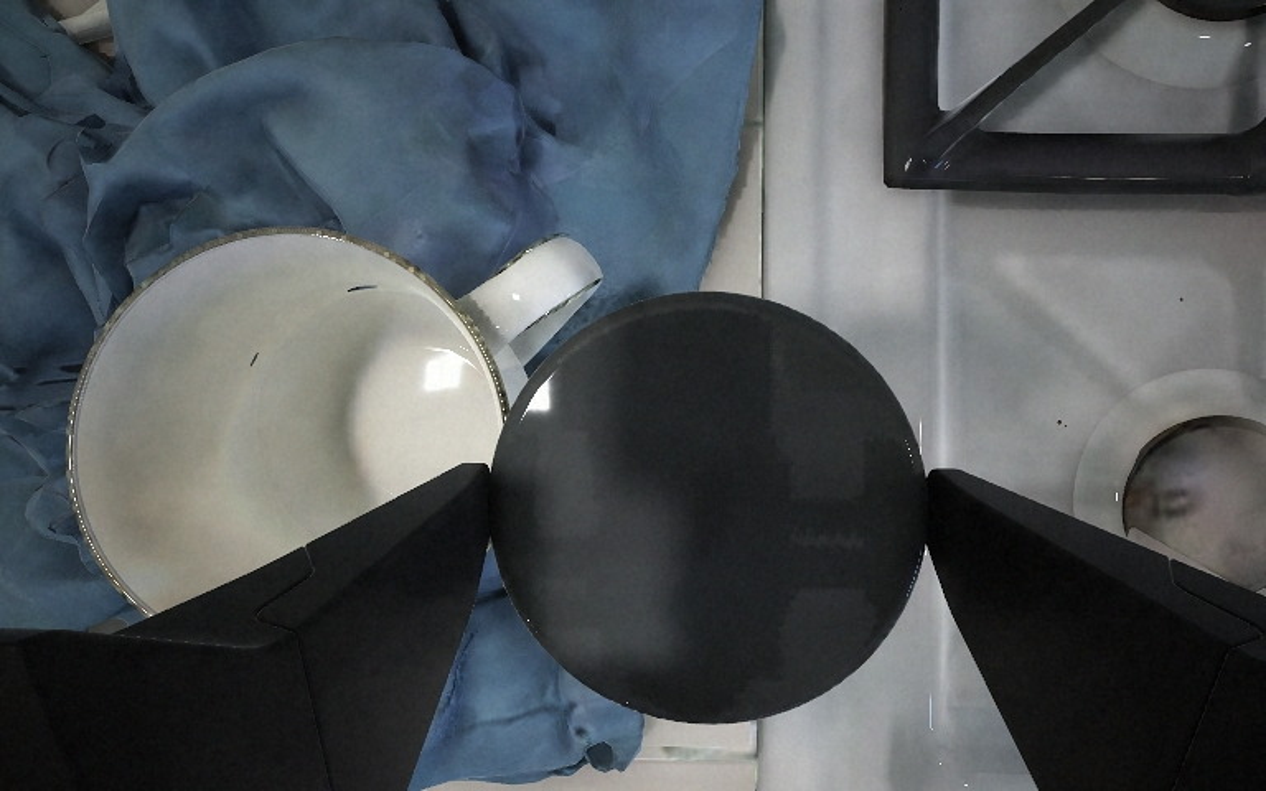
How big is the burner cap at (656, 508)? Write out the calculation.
True size ~ 6.6 cm
Edges: (487, 508), (928, 508)
Apparent size = 928 - 487 = 441 px
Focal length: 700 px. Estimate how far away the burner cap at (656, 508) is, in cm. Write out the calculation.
Depth = focal length * true size / apparent size = 700 * 6.6 / 441 = 10.5 cm
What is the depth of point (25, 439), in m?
0.188
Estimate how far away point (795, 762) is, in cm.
24.7
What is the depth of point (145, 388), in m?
0.157
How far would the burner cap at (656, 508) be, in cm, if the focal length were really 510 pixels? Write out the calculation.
Depth = focal length * true size / apparent size = 510 * 6.6 / 441 = 7.6 cm
